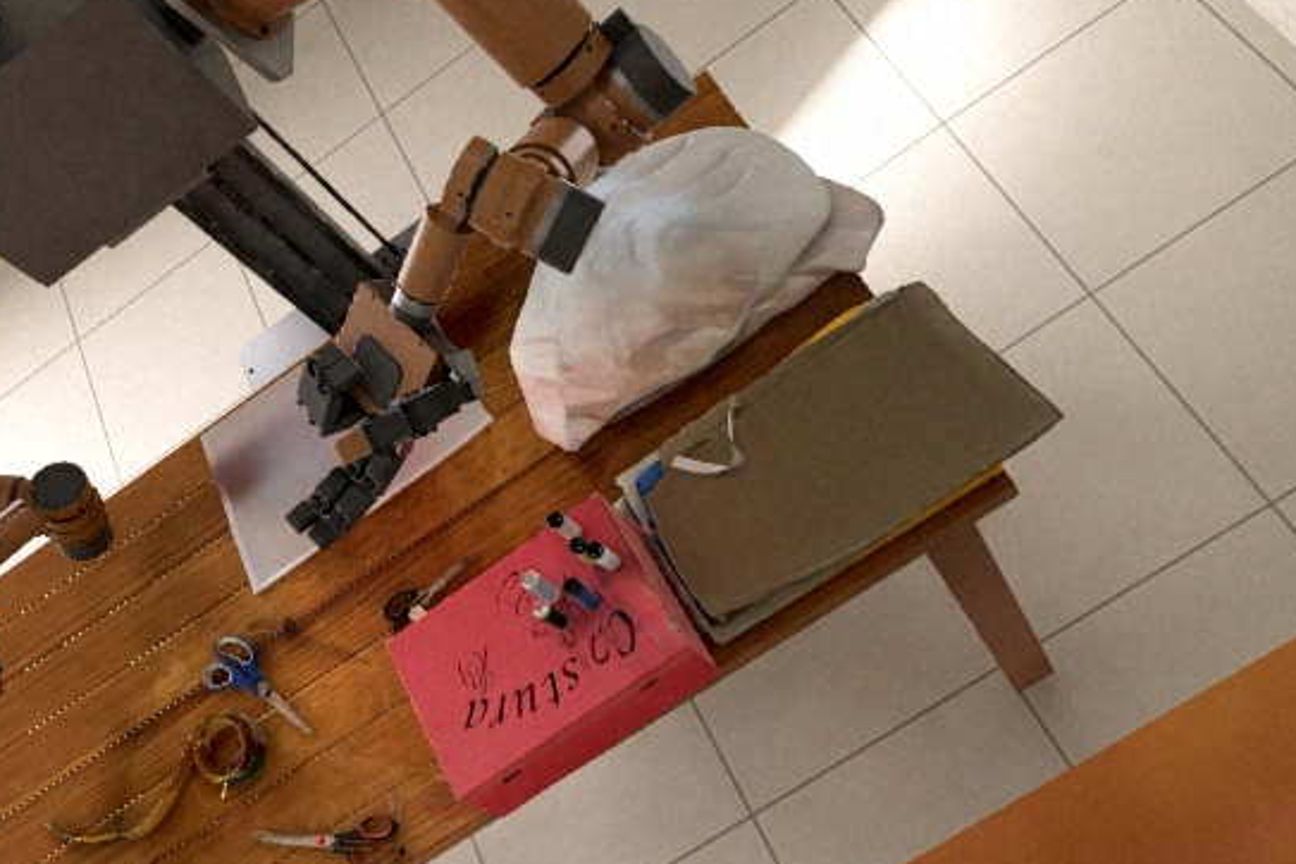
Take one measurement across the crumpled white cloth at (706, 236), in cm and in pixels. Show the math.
Actual size ≈ 42.5 cm
Endpoints: (510, 359), (813, 170)
Apparent size = √((813 − 510)² + (359 − 170)²) = 357 px
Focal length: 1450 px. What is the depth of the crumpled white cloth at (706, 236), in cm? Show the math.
Depth = focal length × actual size ÷ apparent size = 1450 × 42.5 ÷ 357 = 172.6 cm
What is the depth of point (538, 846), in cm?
242.4
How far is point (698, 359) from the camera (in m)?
1.700
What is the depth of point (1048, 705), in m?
2.151
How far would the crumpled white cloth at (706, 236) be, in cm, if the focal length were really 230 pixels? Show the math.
Depth = focal length × actual size ÷ apparent size = 230 × 42.5 ÷ 357 = 27.4 cm
